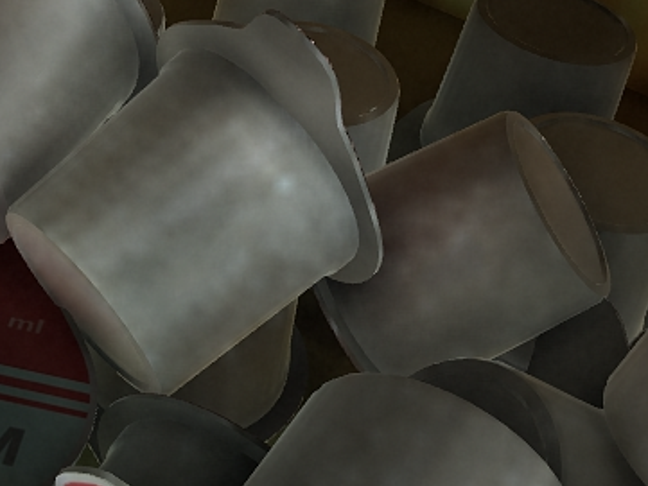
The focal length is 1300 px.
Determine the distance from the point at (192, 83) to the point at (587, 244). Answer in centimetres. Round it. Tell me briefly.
The straight-line distance between the point at (192, 83) and the point at (587, 244) is 6 centimetres.

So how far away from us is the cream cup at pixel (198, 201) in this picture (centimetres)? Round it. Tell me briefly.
The cream cup at pixel (198, 201) appears at a camera distance of 12 centimetres.

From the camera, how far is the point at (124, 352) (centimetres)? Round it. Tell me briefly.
Along the camera's viewing axis, the point at (124, 352) is 13 centimetres out.

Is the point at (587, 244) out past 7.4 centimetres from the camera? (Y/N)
Y

